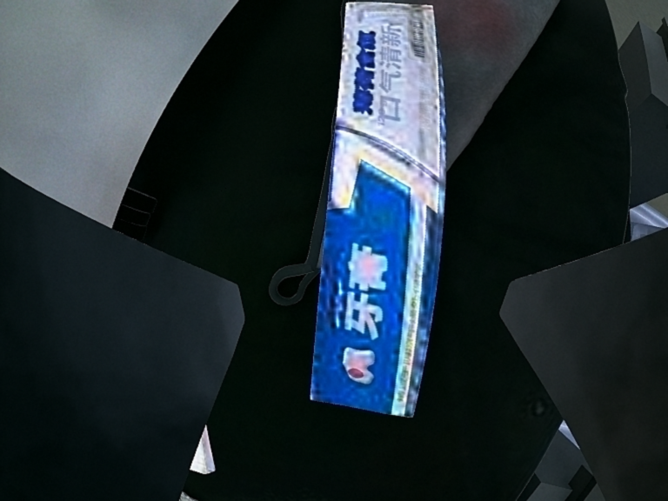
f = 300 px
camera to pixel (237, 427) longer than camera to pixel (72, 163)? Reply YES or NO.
YES

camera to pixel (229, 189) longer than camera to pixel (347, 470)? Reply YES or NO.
YES

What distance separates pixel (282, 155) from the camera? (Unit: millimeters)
I'd say 214 millimetres.

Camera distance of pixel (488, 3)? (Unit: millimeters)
About 158 millimetres.

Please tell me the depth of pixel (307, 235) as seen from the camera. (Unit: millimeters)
201 millimetres from the camera.

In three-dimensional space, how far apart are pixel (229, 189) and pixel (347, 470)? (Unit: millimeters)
About 226 millimetres apart.

